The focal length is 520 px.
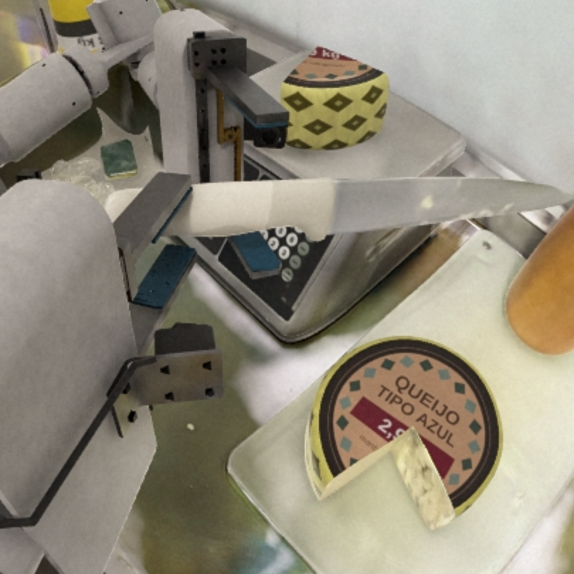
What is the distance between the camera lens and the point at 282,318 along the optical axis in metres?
0.621

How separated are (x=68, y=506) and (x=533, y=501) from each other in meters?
0.547

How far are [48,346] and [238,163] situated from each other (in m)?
0.283

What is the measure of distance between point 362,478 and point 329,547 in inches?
3.31

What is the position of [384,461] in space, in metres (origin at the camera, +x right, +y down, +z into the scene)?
(0.113, 0.189, 0.551)

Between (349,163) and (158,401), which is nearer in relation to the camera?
(158,401)

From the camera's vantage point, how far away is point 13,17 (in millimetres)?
1407

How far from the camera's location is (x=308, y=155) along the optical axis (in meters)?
0.605

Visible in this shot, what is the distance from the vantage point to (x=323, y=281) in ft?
1.957

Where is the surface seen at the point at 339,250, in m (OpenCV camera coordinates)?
(0.059, -0.041, 0.581)

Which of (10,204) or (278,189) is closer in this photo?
(10,204)

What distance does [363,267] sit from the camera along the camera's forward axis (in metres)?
0.626

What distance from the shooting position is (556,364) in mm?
625

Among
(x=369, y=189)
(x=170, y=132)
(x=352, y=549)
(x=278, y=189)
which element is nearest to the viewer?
(x=278, y=189)

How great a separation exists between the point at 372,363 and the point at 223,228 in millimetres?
279

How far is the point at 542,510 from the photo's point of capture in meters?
0.518

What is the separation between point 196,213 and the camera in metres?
0.278
